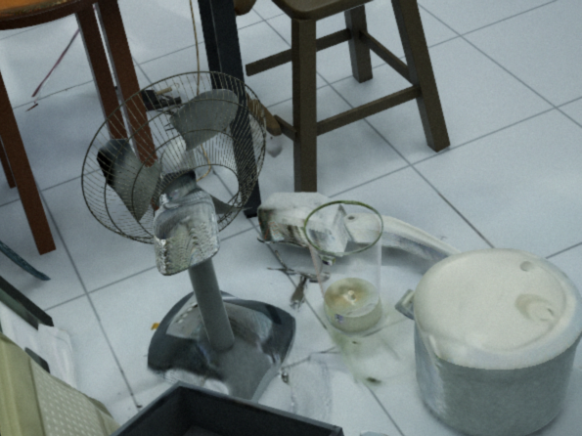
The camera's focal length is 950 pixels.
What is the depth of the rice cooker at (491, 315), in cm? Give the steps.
True size ~ 32.6 cm
Opposite edges: (472, 250), (527, 433)
Size in pixels = sqrt((527 - 472)**2 + (433 - 250)**2) = 191 px
Distance = focal length * true size / size in pixels = 950 * 32.6 / 191 = 162.1 cm
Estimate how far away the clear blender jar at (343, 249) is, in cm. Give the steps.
True size ~ 26.2 cm
Opposite edges: (343, 200), (343, 331)
Size in pixels = 331 - 200 = 131 px
Distance = focal length * true size / size in pixels = 950 * 26.2 / 131 = 190.0 cm
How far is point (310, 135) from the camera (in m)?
2.094
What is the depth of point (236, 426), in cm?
145.5
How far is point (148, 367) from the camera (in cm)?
188.5
